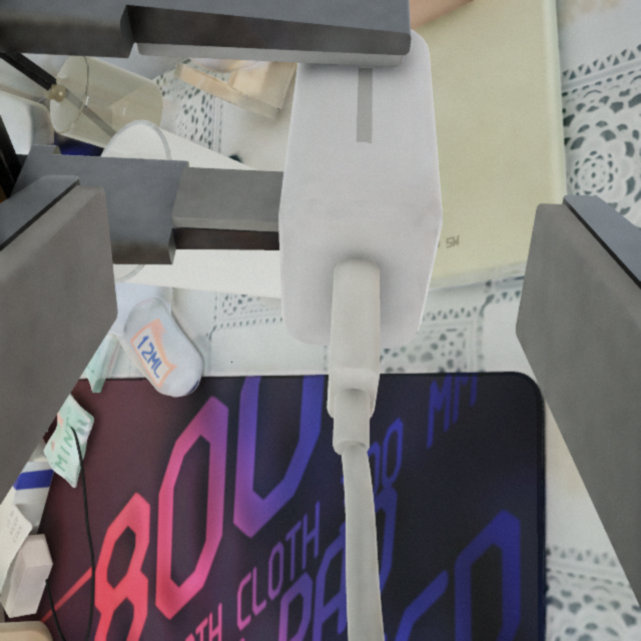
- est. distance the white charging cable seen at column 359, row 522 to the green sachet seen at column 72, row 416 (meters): 0.55
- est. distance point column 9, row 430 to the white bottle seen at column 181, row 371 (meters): 0.42
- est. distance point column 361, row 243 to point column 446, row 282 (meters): 0.25
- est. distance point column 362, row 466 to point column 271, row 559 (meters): 0.35
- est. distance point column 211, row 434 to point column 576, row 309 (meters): 0.43
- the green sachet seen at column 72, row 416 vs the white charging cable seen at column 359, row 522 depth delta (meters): 0.51
